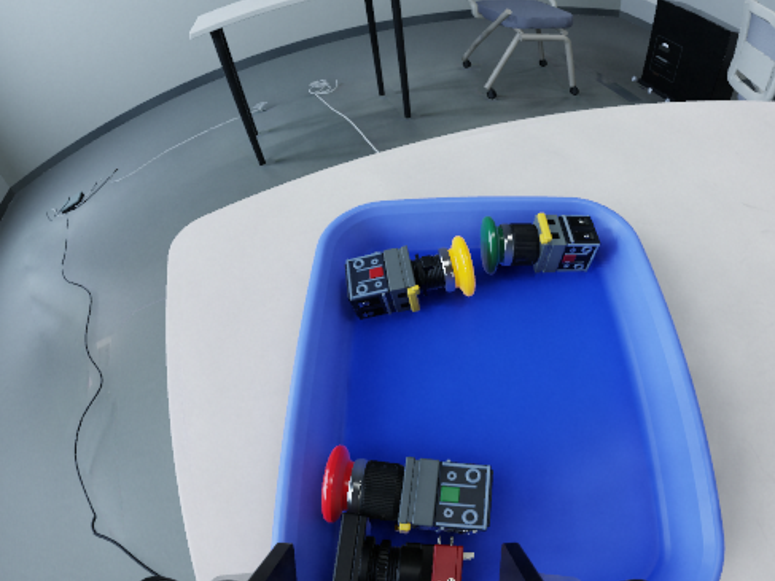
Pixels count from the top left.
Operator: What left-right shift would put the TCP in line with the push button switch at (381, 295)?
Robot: left 0.012m
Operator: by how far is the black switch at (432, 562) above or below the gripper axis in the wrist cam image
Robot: down 0.014m
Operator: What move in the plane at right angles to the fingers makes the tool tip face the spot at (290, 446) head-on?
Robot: left 0.054m; up 0.037m
